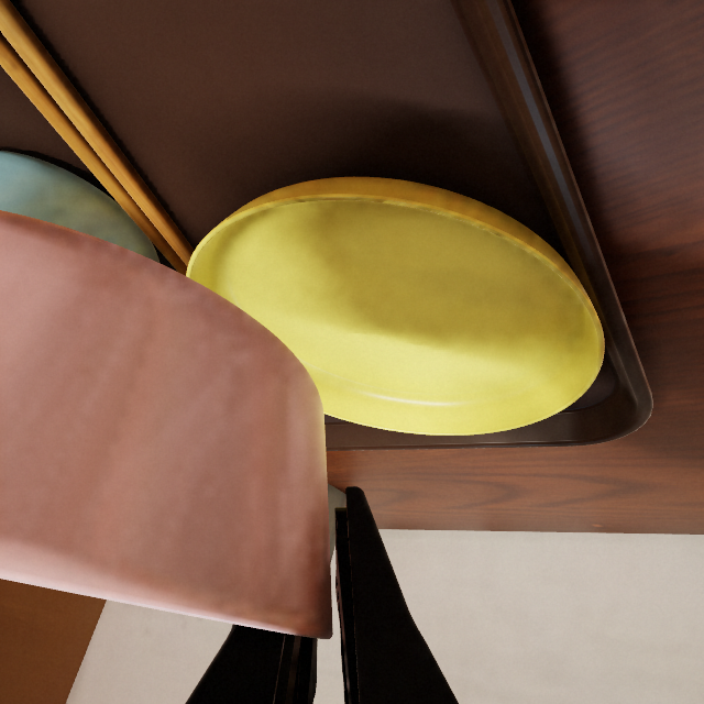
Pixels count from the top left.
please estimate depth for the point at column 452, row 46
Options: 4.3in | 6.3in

6.3in

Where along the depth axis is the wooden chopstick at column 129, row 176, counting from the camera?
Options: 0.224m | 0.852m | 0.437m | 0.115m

0.224m

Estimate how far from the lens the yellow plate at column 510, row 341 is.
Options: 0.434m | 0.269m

0.269m

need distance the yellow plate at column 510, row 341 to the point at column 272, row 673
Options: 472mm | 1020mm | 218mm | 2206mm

218mm

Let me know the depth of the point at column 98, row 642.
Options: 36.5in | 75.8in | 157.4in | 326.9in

36.5in

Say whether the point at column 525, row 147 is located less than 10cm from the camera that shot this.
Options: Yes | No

No

